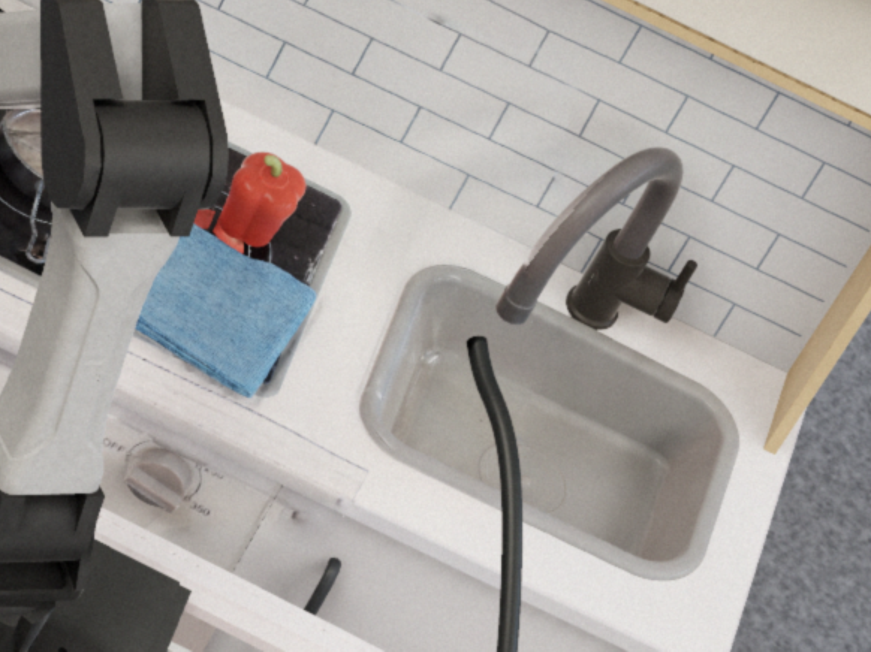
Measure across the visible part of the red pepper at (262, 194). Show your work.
True size ≈ 6.0 cm
Edge pixels: (234, 237), (285, 161)
Size in the image = √((285 - 234)² + (237 - 161)²) = 92 px
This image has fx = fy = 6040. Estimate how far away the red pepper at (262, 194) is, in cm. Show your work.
Depth = focal length · true size / size in the image = 6040 · 6.0 / 92 = 393.9 cm
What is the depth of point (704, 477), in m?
3.965
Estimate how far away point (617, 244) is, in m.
3.974
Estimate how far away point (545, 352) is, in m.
4.016
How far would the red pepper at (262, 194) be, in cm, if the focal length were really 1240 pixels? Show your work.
Depth = focal length · true size / size in the image = 1240 · 6.0 / 92 = 80.9 cm
